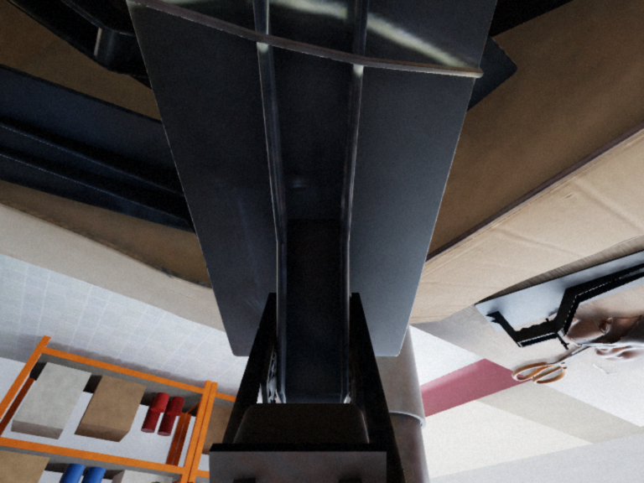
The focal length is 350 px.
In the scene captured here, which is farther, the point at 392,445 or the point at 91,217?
the point at 91,217

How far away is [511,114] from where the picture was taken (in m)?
0.239

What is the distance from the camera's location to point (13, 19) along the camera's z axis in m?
0.256

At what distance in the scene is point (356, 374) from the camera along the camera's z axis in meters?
0.122

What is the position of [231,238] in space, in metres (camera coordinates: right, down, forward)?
(-0.041, -0.001, 0.159)

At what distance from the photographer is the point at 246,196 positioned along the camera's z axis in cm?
14.0

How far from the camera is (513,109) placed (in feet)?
0.785

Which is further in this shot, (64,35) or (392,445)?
(64,35)

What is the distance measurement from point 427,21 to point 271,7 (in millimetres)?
42

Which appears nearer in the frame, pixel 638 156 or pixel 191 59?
pixel 191 59

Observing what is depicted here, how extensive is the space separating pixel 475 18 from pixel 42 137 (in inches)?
8.87

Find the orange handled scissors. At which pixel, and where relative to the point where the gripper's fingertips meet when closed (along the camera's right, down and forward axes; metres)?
(580,350), offset (0.523, 0.185, 0.533)

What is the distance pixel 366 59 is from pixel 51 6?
0.673ft

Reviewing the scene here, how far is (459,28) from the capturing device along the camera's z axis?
0.096 m

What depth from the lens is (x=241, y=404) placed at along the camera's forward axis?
110mm

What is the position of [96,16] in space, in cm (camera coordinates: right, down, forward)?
(-11.5, -11.5, 17.9)

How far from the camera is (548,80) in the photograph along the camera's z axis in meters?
0.223

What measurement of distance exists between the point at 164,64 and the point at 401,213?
100 millimetres
